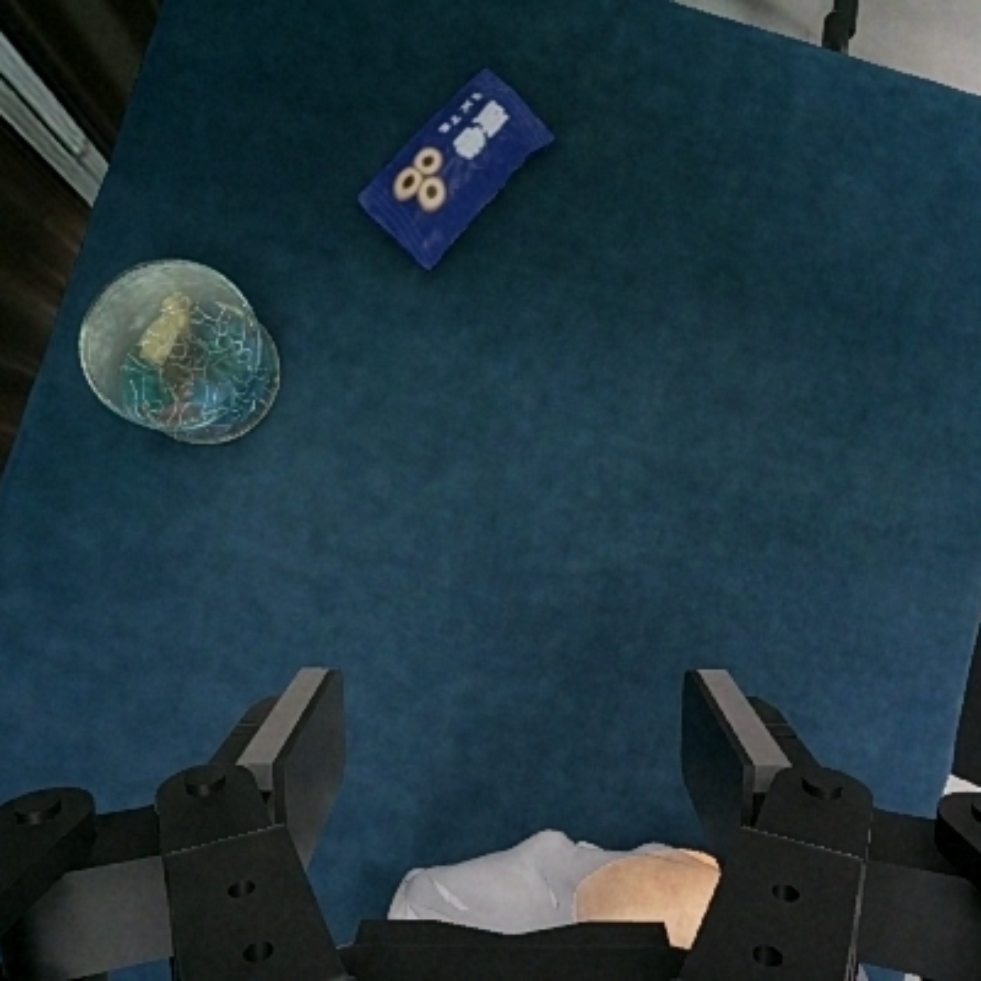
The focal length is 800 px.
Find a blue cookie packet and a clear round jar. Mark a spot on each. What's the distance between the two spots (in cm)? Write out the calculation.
Blue cookie packet: pixel (423, 207), depth ≈ 49.6 cm
Clear round jar: pixel (258, 408), depth ≈ 47.5 cm
Difference in the image plane ≈ 15.8 cm
Depth difference = 49.6 - 47.5 = 2.1 cm
Distance = √(difference in the image plane² + depth difference²) = √(15.8² + 2.1²) = 15.9 cm
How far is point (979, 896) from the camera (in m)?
0.093
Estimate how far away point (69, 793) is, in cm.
10.2
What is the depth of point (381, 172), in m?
0.503
